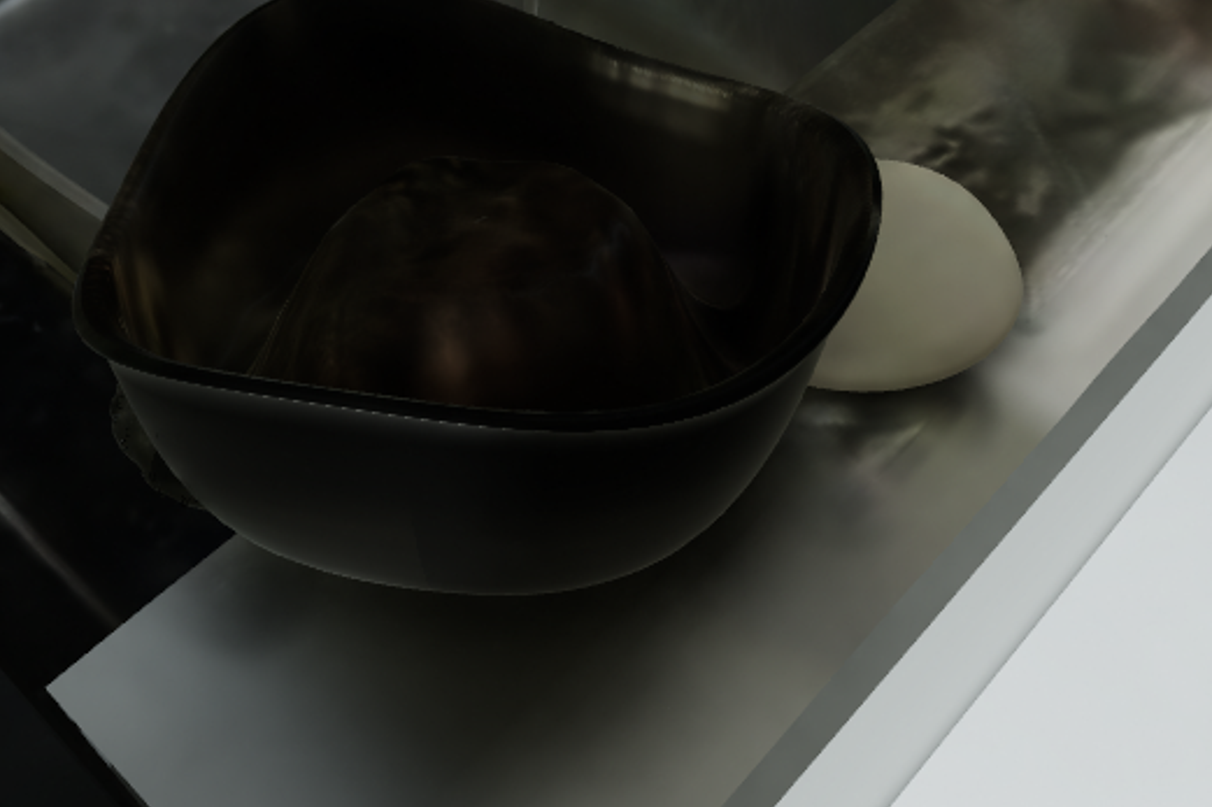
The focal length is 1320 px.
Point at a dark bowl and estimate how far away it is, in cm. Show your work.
Pixel: (375, 280)
Endpoints: (117, 190), (795, 411)
Span in the image = sqrt((795 - 117)**2 + (411 - 190)**2) = 713 px
Physical span ~ 10.1 cm
Depth = focal length * physical span / span in the image = 1320 * 10.1 / 713 = 18.7 cm
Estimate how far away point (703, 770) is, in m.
0.189
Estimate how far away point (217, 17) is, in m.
0.847
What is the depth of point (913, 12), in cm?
28.7
